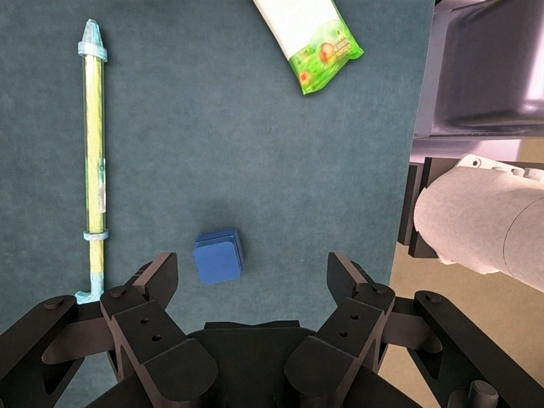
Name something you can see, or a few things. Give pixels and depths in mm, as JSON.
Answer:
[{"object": "blue block", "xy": [225, 246], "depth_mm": 361}]

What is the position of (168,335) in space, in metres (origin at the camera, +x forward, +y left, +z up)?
(0.067, 0.028, -0.035)

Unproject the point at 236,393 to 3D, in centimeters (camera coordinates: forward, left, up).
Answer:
(5.8, 0.8, -4.4)

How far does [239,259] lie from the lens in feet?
1.274

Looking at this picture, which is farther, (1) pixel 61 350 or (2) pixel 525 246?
(2) pixel 525 246

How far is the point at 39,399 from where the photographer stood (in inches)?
2.79

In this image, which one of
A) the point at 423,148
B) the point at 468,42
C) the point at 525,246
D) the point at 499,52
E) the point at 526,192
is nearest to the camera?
the point at 525,246

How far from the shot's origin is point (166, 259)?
0.417 ft

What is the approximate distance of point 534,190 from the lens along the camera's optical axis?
0.975ft

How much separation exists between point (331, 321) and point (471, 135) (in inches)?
24.46

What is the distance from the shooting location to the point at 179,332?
0.068 metres

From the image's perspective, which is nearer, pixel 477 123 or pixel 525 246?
pixel 525 246

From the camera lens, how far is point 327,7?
0.329 metres

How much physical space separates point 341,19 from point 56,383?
0.428m

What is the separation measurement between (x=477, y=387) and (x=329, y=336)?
35 millimetres

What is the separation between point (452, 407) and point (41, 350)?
11.1 cm

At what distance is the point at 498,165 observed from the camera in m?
0.402

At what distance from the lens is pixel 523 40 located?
377 mm
